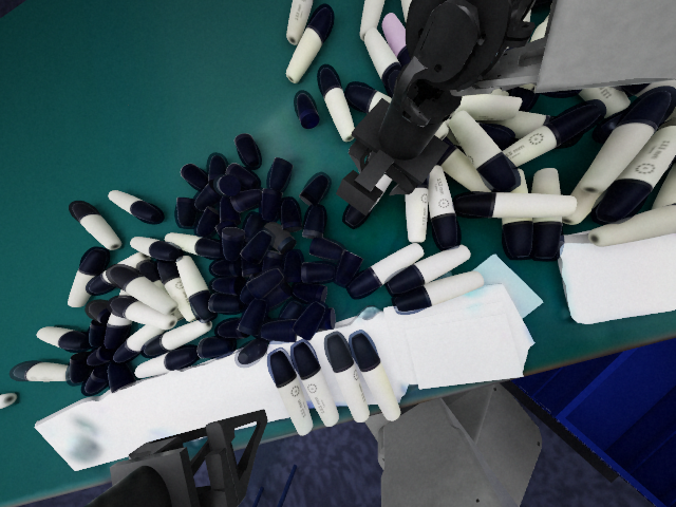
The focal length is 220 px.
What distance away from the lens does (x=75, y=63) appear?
55.6cm

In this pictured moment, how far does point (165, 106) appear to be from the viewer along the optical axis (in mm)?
496

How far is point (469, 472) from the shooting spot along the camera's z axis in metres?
0.324

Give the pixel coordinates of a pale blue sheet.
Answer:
[522, 293]

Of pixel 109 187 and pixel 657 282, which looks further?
pixel 109 187

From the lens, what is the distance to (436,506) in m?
0.314

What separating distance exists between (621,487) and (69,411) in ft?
6.156

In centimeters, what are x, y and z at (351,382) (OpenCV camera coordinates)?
(2.1, 20.2, 34.1)

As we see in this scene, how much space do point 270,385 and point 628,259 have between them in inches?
22.63

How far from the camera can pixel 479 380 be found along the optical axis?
33.6cm

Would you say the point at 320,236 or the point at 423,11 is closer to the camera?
the point at 423,11

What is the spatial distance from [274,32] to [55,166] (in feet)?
2.049

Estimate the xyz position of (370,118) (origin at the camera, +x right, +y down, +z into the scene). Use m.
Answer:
(0.039, -0.161, 0.262)

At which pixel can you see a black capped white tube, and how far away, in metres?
(663, 150), 0.276 metres

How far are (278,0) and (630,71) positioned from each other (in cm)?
62.8

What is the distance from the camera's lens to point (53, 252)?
0.524 m

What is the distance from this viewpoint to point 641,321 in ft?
1.040

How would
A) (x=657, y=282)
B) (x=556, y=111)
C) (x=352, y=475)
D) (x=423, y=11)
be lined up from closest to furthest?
(x=423, y=11)
(x=657, y=282)
(x=556, y=111)
(x=352, y=475)

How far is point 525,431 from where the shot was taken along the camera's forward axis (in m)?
0.647
